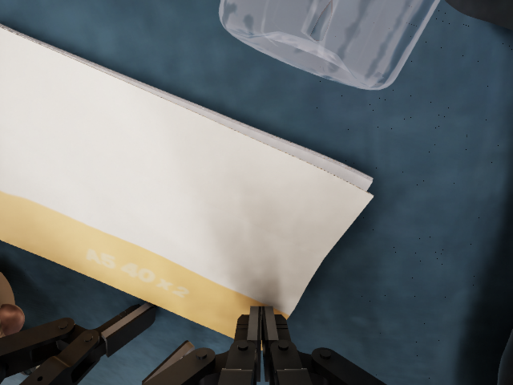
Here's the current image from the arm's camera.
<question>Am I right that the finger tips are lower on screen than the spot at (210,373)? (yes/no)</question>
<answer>No</answer>
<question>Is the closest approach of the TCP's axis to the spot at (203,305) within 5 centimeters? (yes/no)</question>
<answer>Yes</answer>
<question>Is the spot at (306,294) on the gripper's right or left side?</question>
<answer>Right</answer>
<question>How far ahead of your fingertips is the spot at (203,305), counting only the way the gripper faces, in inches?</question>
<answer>1.0 inches</answer>
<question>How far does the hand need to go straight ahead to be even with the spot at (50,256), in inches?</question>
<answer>1.7 inches</answer>
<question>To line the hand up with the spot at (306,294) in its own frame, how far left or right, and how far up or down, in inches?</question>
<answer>Right by 1.1 inches / up by 0.7 inches</answer>
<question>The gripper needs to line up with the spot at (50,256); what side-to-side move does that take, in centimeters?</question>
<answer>Left by 15.3 centimeters</answer>
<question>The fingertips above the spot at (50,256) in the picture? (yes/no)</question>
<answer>No</answer>
